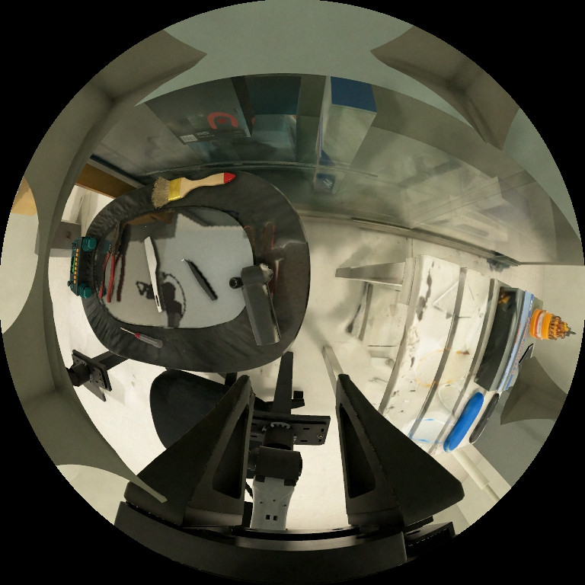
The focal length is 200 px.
By how much does the camera's distance to the wide paint brush located at (170, 188) exceed its distance to the rectangular box located at (507, 305)? Report lengths in millimetres.
approx. 137 mm
Which of pixel (218, 212) and pixel (444, 366) is the camera farther from?
pixel (218, 212)
How far off is pixel (228, 218) from whoever took this picture? Report lengths in millimetres.
approx. 346 mm
Which is at less depth: pixel (97, 248) or pixel (475, 348)?
pixel (475, 348)
